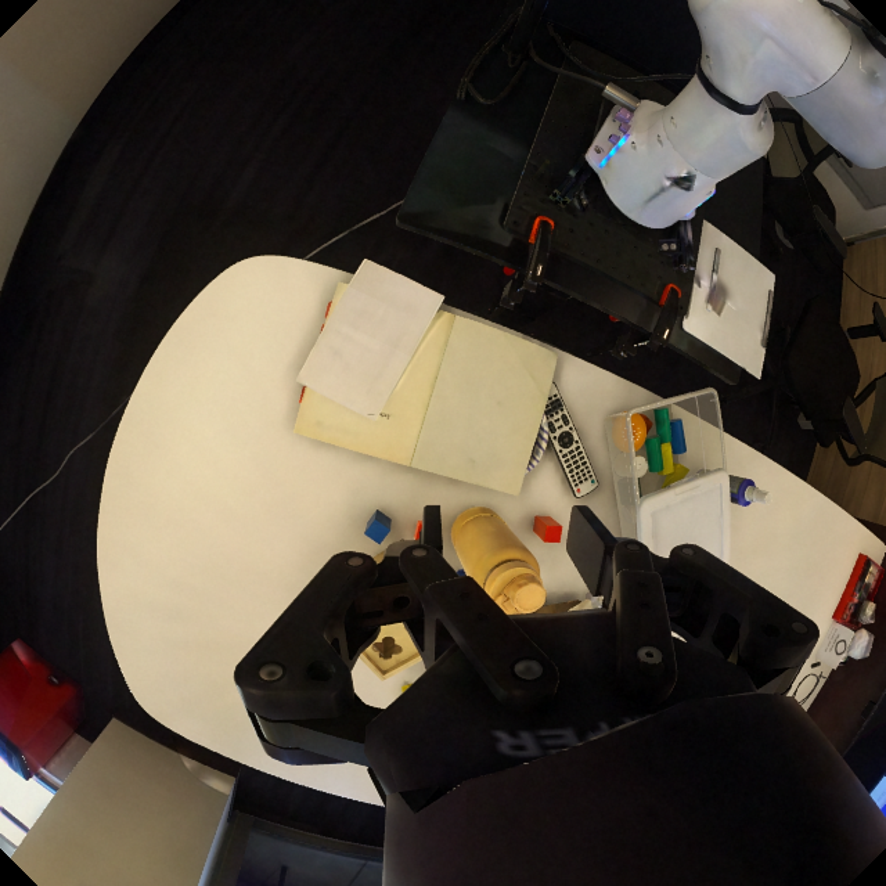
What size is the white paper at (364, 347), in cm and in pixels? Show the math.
True size ~ 21.7 cm
Endpoints: (336, 401), (404, 275)
Apparent size = sqrt((404 - 336)**2 + (401 - 275)**2) = 143 px
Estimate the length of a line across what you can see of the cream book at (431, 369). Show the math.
True size ~ 23.9 cm
Endpoints: (404, 464), (448, 313)
Apparent size = sqrt((448 - 404)**2 + (464 - 313)**2) = 157 px
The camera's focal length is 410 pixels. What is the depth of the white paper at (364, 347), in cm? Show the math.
Depth = focal length * true size / apparent size = 410 * 21.7 / 143 = 62.2 cm
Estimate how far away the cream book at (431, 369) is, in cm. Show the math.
Depth = focal length * true size / apparent size = 410 * 23.9 / 157 = 62.4 cm
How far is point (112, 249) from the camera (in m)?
1.188
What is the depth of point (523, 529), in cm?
70.0
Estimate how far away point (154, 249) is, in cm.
121.8
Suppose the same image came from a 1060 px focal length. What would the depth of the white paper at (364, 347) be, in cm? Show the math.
Depth = focal length * true size / apparent size = 1060 * 21.7 / 143 = 160.9 cm
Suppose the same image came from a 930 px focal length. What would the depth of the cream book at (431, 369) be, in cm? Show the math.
Depth = focal length * true size / apparent size = 930 * 23.9 / 157 = 141.6 cm
